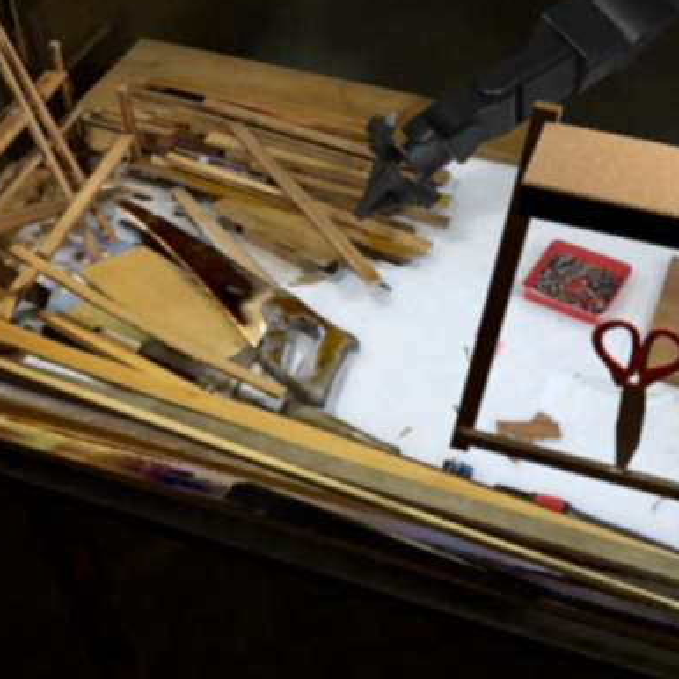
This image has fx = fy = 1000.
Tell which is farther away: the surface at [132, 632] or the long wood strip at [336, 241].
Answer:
the surface at [132, 632]
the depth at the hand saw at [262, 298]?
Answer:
1.28 meters
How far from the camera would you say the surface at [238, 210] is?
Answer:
1.38 meters
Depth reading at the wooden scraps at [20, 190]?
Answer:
1.46 meters
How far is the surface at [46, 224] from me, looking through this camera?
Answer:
1.42 meters
